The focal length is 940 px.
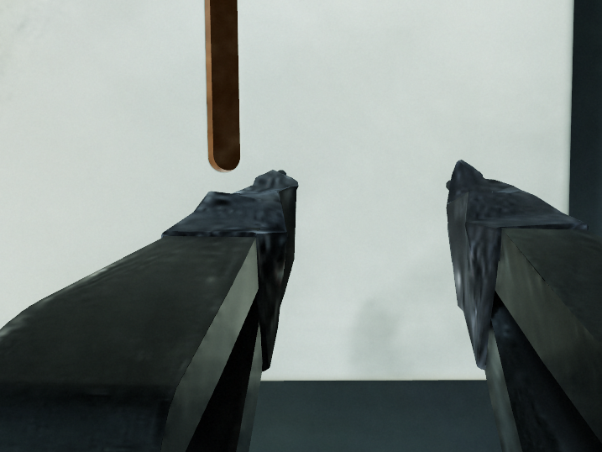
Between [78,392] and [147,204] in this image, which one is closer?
[78,392]

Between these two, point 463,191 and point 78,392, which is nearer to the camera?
point 78,392

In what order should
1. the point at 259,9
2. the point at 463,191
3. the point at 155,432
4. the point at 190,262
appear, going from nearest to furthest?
the point at 155,432 < the point at 190,262 < the point at 463,191 < the point at 259,9

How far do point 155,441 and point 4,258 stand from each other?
14.0 cm

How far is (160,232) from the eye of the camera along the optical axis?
205 millimetres

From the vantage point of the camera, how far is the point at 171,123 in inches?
7.96

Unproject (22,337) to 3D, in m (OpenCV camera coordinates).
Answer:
(-0.026, 0.010, 0.090)

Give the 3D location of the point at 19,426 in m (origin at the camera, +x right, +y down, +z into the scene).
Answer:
(-0.023, 0.016, 0.078)

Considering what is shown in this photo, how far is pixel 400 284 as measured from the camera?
8.05 inches

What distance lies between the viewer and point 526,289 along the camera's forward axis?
109 mm

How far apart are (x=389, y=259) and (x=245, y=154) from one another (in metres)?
0.039

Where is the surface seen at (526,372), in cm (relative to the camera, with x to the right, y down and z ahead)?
(3.0, 1.9, 12.3)

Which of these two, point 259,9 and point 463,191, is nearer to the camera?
point 463,191

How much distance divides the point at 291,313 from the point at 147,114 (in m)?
0.053

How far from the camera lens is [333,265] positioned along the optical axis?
205 mm

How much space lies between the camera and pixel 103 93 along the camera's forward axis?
20.2cm

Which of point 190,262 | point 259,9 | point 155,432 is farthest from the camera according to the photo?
point 259,9

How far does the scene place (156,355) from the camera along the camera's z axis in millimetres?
86

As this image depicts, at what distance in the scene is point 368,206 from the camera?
0.665 feet

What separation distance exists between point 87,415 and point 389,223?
0.131 m

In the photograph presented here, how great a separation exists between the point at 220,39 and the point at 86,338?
8.44 inches

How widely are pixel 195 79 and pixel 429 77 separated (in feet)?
0.164

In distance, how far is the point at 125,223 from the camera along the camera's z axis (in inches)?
8.07
